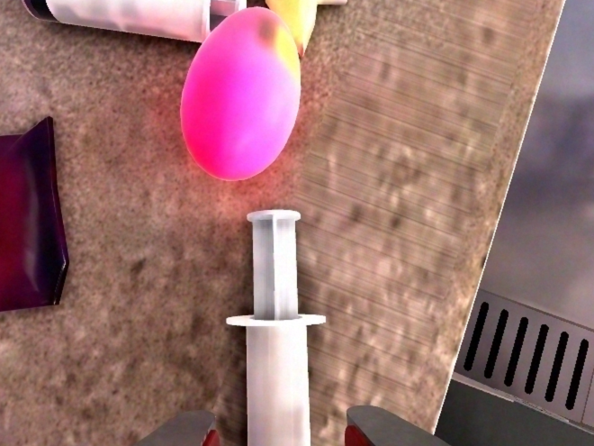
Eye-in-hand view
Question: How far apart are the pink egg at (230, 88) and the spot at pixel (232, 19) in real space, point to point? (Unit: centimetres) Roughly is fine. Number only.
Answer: 4

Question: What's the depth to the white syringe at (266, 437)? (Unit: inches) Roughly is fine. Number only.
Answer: 6

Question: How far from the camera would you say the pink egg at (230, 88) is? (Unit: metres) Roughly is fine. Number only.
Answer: 0.16

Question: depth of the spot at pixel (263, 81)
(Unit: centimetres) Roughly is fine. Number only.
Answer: 16

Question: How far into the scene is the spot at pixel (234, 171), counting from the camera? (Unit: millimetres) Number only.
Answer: 175

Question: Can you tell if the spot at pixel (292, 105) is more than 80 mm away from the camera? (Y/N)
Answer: Y

